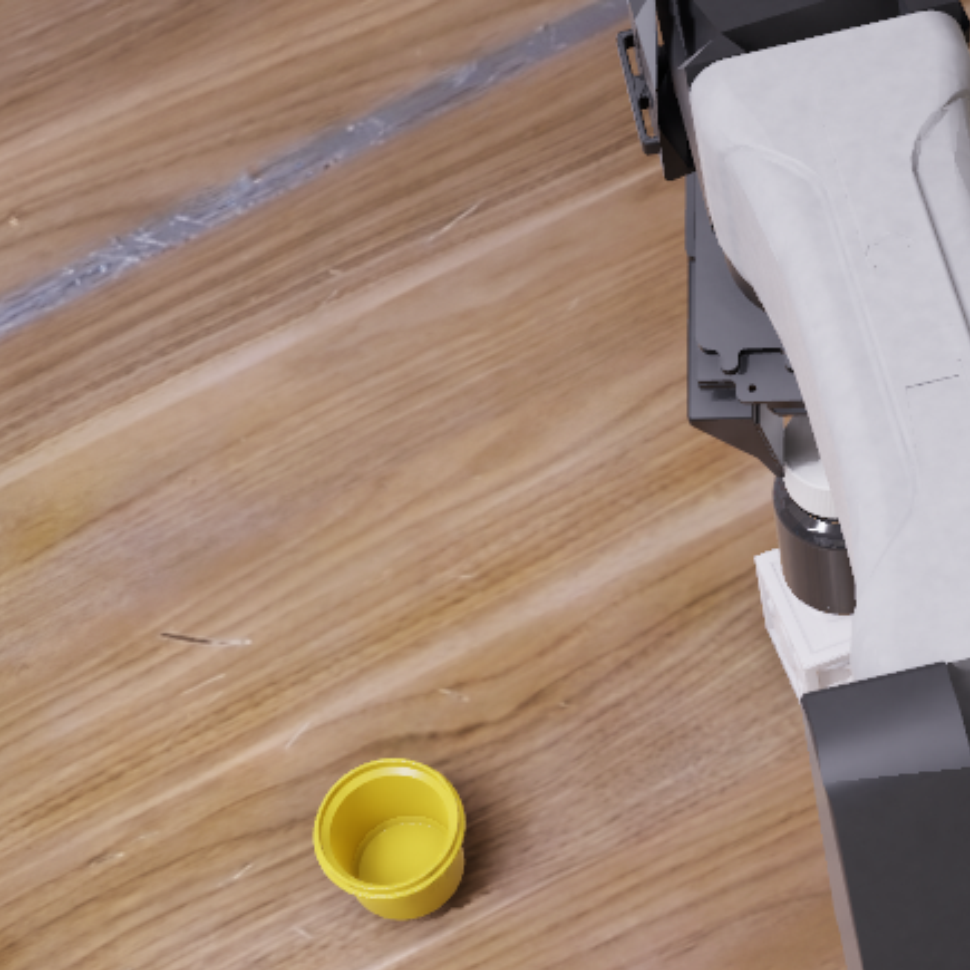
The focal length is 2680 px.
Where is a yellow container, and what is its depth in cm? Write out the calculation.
Position in the image: (415, 852)
Endpoints: (390, 758), (390, 918)
Size in pixels = 918 - 758 = 160 px
True size ≈ 5.9 cm
Depth = focal length * true size / size in pixels = 2680 * 5.9 / 160 = 98.8 cm
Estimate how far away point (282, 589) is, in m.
1.08
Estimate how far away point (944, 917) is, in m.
0.53
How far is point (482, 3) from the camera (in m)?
1.22
